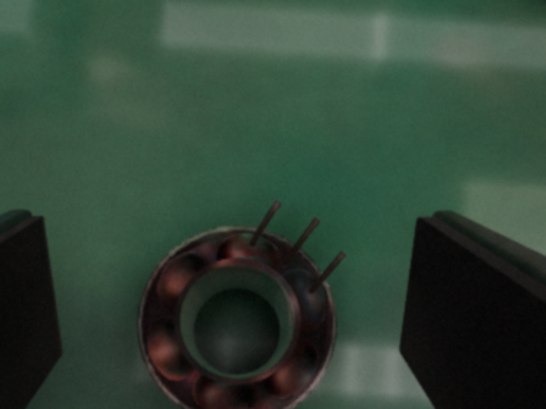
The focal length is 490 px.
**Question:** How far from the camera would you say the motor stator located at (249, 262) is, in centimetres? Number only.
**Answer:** 10.7

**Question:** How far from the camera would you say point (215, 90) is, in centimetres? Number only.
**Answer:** 16.2

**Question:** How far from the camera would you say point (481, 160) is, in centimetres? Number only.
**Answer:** 16.1

